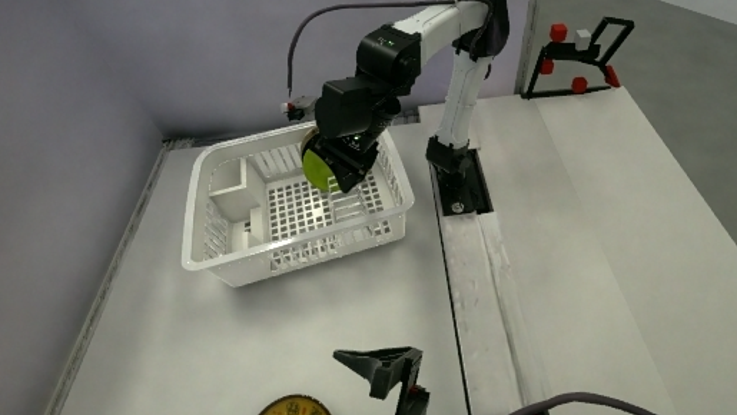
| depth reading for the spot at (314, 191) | 976 millimeters |
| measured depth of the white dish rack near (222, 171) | 952 millimeters |
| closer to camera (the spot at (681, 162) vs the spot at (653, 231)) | the spot at (653, 231) |
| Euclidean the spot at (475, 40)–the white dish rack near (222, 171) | 636 millimeters |
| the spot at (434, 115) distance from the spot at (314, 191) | 403 millimeters |
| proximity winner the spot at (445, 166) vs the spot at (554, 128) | the spot at (445, 166) |
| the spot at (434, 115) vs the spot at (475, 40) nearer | the spot at (475, 40) |
